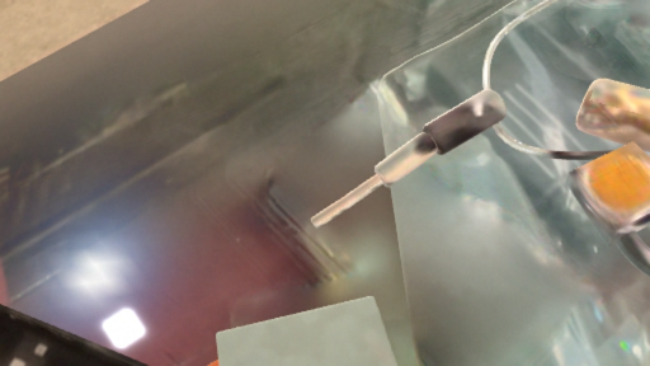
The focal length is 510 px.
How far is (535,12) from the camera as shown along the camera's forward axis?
6.59 inches

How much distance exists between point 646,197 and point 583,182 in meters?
0.014

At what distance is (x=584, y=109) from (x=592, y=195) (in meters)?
0.025

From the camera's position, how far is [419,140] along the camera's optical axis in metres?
0.141

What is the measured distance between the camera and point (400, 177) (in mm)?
140

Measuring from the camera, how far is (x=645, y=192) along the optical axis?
11.9 cm

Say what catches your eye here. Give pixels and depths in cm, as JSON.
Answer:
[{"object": "thin curved cable", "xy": [574, 156], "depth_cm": 13.6}, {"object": "small orange grey container", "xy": [623, 177], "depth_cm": 12.2}]

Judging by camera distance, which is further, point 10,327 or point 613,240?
point 10,327

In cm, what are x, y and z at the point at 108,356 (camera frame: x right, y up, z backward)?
(-5.5, -4.4, -13.1)

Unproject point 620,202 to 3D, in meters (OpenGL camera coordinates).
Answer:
(0.068, -0.005, -0.118)

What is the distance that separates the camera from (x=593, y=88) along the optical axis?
13.2 centimetres

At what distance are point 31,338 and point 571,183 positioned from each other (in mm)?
149

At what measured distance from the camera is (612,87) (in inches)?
5.13

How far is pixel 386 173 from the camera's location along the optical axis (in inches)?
5.45

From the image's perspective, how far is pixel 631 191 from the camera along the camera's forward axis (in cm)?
11.9

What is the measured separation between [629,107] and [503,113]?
30 mm

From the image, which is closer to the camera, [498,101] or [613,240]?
[613,240]
